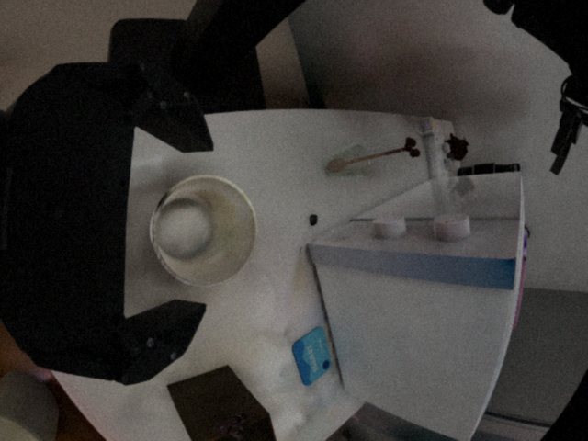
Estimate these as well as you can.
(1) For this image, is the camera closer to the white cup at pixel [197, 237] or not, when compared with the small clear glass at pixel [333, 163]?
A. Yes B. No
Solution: A
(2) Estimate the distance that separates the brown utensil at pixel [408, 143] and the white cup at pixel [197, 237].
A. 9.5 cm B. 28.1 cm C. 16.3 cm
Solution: B
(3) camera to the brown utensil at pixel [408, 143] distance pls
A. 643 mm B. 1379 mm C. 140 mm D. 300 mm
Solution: D
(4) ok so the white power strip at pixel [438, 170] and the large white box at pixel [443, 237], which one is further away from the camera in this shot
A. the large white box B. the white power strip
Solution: B
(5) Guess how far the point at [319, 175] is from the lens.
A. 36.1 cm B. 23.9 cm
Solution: A
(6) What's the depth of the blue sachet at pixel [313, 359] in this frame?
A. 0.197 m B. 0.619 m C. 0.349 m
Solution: C
